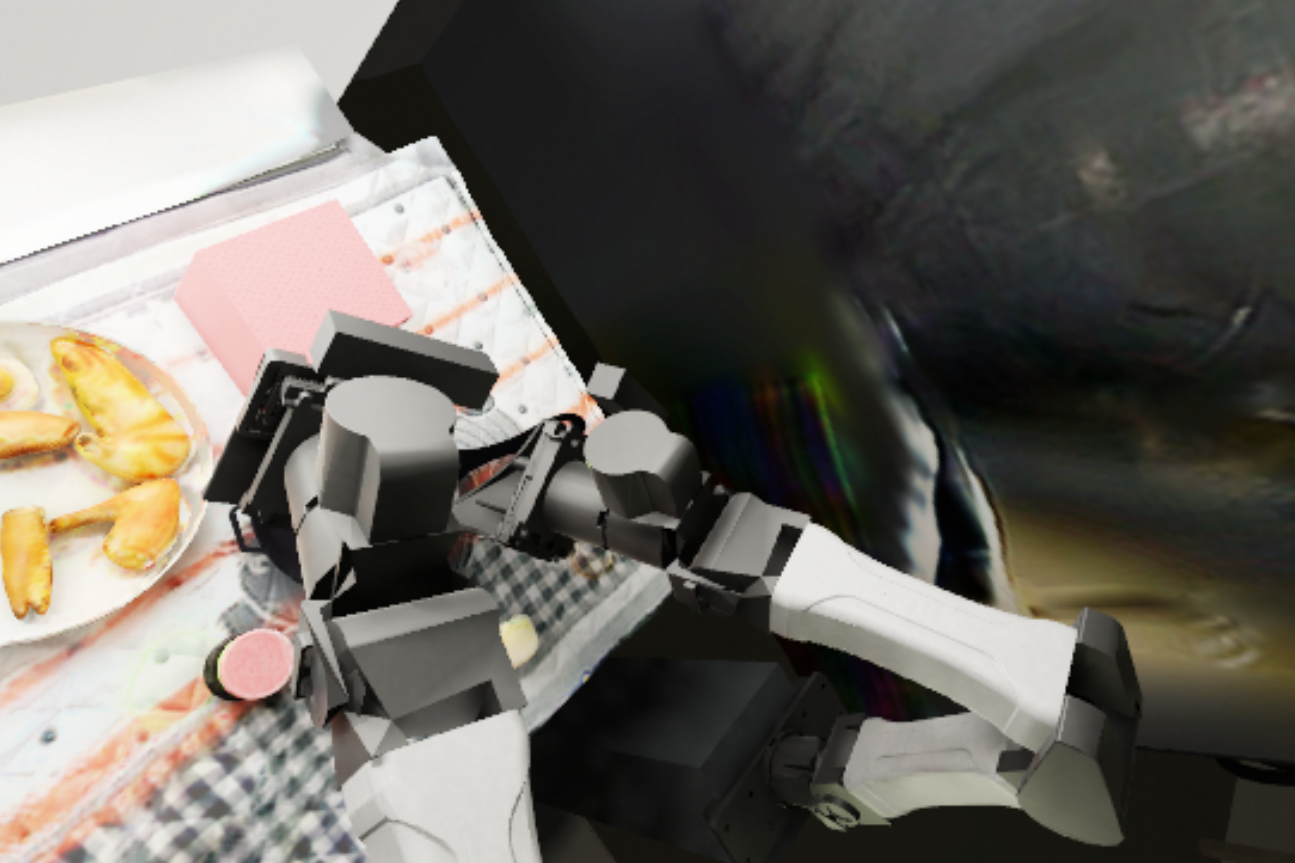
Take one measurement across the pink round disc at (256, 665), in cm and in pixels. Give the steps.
Real size ≈ 4.4 cm
Endpoints: (256, 628), (256, 698)
Apparent size = 698 - 628 = 70 px
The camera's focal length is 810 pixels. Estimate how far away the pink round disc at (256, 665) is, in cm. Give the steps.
Depth = focal length * real size / apparent size = 810 * 4.4 / 70 = 50.9 cm
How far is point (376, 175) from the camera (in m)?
0.703
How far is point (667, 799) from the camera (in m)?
0.856
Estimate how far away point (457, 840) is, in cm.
30.9
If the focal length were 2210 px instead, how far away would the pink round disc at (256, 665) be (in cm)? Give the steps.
Depth = focal length * real size / apparent size = 2210 * 4.4 / 70 = 138.9 cm
